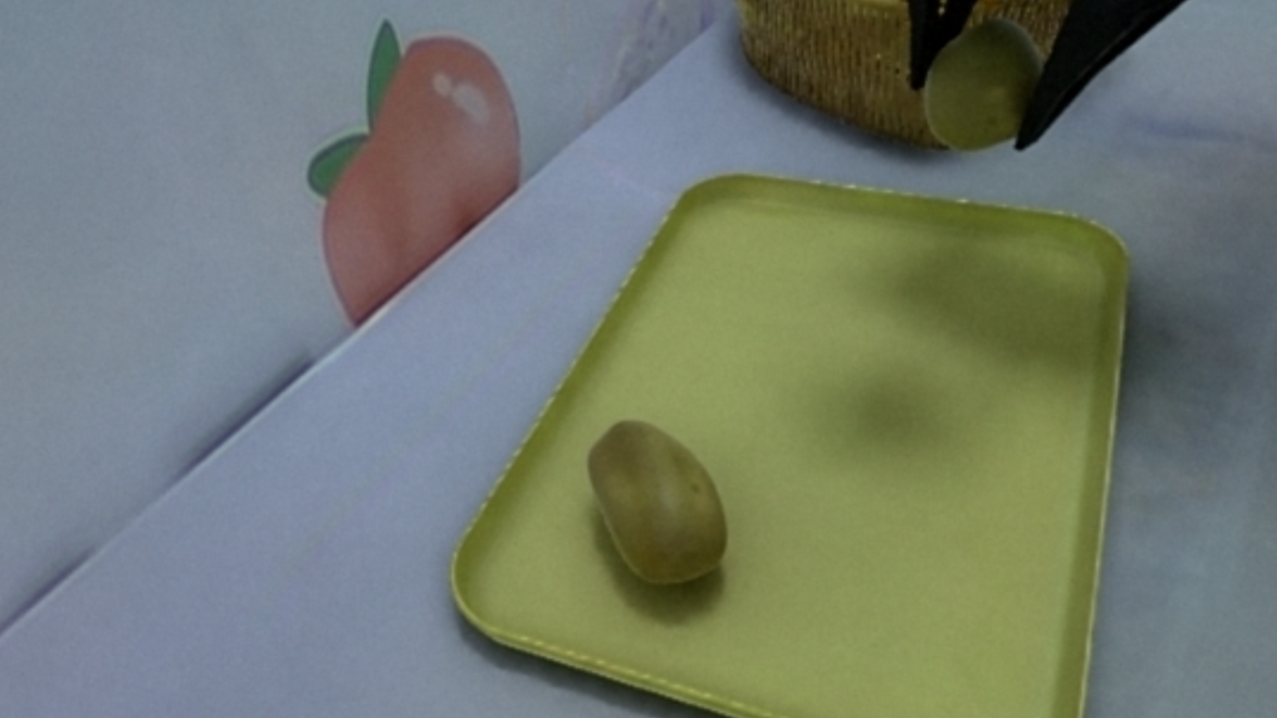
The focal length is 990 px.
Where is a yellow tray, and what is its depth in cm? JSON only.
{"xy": [802, 353], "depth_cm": 44.4}
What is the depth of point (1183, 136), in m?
0.538
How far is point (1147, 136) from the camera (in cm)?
54.2
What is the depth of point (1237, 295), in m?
0.447
